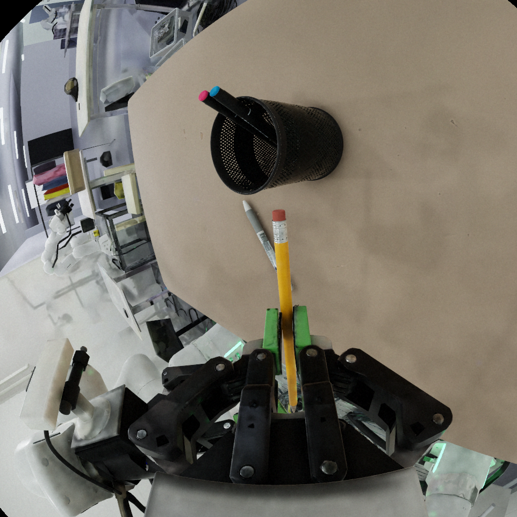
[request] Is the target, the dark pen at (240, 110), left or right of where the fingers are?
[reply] left
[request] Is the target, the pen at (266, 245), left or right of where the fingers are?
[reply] left
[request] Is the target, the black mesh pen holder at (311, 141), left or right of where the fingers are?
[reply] right
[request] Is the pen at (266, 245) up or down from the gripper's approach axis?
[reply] down
